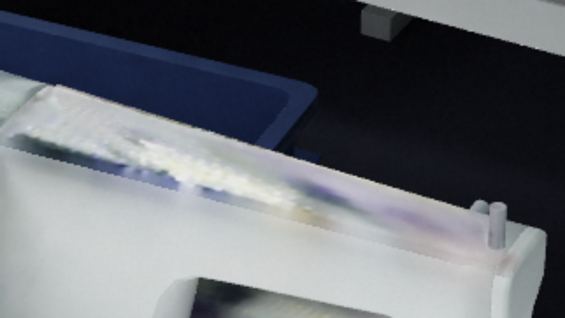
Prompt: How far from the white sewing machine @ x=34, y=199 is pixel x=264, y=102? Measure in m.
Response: 0.92 m

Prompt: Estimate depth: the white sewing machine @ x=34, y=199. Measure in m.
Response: 3.33 m

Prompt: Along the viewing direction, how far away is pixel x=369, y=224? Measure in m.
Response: 3.20 m

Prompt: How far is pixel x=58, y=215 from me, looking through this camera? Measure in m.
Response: 3.33 m

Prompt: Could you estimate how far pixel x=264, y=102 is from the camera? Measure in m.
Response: 4.22 m

